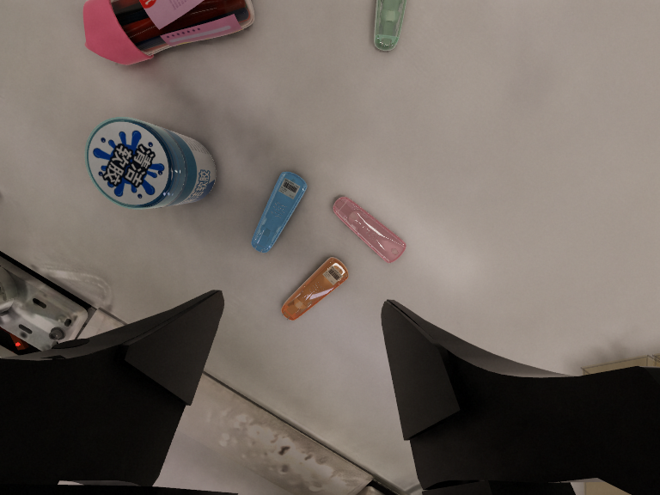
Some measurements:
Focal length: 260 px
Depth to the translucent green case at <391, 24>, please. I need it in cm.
22.4 centimetres.
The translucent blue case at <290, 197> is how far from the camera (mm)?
257 millimetres.
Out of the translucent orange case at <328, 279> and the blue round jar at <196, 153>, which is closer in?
The blue round jar.
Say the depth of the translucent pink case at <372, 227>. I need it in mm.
263 millimetres.
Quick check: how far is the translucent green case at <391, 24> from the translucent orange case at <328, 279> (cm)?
23.7 centimetres.
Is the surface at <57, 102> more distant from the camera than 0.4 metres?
No.
